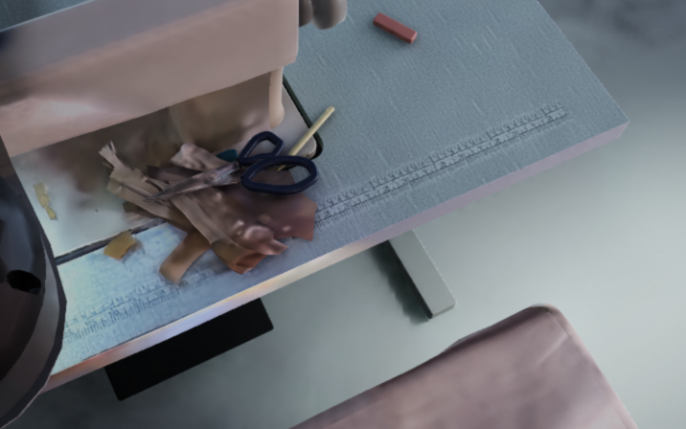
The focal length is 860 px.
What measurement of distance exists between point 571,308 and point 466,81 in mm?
791

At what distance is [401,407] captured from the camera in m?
1.13

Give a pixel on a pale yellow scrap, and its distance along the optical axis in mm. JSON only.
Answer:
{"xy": [45, 199], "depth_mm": 944}

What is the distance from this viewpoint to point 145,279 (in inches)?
36.00

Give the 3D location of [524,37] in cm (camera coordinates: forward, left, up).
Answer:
(109.8, -23.3, 22.7)

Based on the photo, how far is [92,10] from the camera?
0.77 metres

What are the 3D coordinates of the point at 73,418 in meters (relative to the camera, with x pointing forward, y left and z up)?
(1.536, 0.483, -0.366)

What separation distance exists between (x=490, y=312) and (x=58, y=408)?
2.713 feet

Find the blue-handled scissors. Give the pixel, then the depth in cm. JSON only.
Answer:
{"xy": [275, 159], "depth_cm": 95.8}

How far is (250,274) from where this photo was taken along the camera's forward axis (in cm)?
92.6

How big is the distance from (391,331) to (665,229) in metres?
0.63

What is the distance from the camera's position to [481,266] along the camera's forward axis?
172.8 centimetres

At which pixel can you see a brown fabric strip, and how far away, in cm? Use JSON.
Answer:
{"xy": [188, 248], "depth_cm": 92.7}

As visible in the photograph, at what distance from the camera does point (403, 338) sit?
164.8 cm

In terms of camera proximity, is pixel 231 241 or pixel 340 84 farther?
pixel 340 84

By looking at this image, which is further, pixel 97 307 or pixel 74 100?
pixel 97 307

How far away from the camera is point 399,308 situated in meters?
1.68

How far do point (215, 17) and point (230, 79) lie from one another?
94 millimetres

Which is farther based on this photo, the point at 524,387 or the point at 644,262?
the point at 644,262

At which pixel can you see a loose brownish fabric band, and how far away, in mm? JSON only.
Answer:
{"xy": [248, 234], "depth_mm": 923}

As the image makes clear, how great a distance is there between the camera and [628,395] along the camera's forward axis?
1630mm
